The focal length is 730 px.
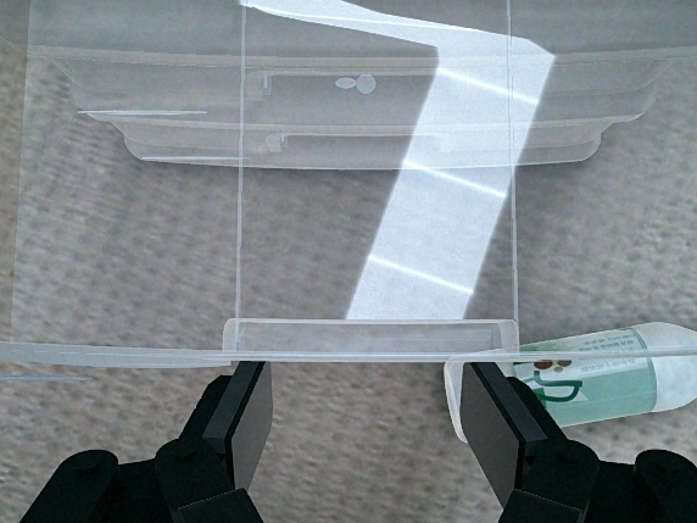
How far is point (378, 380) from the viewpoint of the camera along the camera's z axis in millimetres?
322

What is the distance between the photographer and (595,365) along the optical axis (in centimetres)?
28.6

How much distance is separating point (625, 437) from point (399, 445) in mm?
99

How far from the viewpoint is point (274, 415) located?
32.0 cm

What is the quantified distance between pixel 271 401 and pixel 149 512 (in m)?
0.053

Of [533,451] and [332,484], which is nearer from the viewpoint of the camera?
[533,451]

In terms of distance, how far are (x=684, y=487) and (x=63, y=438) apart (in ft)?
0.860

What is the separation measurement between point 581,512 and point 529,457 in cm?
2.6

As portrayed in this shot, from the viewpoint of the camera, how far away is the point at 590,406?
286 mm

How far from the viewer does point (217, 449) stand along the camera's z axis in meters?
0.158

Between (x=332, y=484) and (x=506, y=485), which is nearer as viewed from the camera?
(x=506, y=485)

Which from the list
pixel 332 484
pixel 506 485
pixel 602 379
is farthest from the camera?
pixel 332 484

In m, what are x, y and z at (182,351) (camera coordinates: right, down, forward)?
(-0.033, 0.018, 0.144)

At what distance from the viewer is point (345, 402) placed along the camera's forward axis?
1.051 ft

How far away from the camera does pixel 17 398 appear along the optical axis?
12.63 inches

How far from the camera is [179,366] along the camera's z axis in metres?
0.192

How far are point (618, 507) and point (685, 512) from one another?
1.4 centimetres

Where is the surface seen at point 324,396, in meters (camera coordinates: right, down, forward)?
(-0.010, 0.060, 0.321)

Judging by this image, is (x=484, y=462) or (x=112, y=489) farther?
(x=484, y=462)

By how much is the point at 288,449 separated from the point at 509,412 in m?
0.172

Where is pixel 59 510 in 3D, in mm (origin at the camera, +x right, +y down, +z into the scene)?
(-54, 46, 135)

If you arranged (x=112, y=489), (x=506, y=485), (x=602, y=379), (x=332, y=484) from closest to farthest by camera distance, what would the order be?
(x=112, y=489), (x=506, y=485), (x=602, y=379), (x=332, y=484)

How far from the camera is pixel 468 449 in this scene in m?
0.318
